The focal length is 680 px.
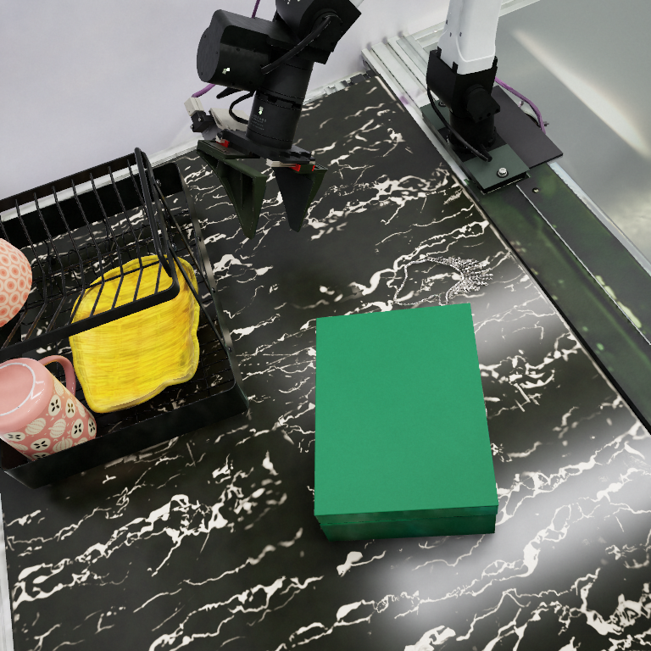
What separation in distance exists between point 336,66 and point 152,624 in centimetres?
92.3

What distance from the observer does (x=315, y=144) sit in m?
1.067

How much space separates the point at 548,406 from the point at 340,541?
0.274 m

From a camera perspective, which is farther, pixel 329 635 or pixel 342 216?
pixel 342 216

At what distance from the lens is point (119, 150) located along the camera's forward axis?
115.3 centimetres

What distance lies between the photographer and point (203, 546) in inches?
29.12

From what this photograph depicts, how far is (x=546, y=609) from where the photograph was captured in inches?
25.43

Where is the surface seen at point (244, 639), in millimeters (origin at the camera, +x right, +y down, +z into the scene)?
(-81, 314, 679)

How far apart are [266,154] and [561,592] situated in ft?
1.810

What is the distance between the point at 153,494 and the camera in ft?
2.572

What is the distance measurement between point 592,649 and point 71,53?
1007 millimetres

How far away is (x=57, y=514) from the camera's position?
79.2 cm

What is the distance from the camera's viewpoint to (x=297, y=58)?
750 millimetres

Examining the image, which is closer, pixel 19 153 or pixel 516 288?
pixel 516 288

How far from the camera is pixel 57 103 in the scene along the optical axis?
1051mm

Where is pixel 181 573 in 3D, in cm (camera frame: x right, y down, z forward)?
(-15.4, 26.5, 72.7)

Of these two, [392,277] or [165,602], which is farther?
[392,277]
